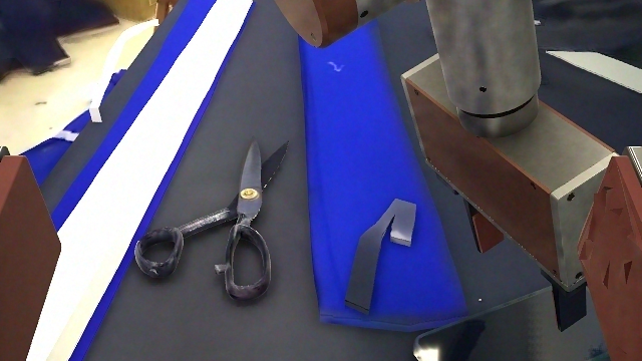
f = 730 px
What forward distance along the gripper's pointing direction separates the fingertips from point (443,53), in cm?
Approximately 24.1 cm.

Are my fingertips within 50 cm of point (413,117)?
Yes

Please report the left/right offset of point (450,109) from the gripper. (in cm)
Probably 7.9 cm to the right.

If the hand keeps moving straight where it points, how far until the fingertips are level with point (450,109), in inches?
That'd be 10.4 in.

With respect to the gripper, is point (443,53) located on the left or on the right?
Right!

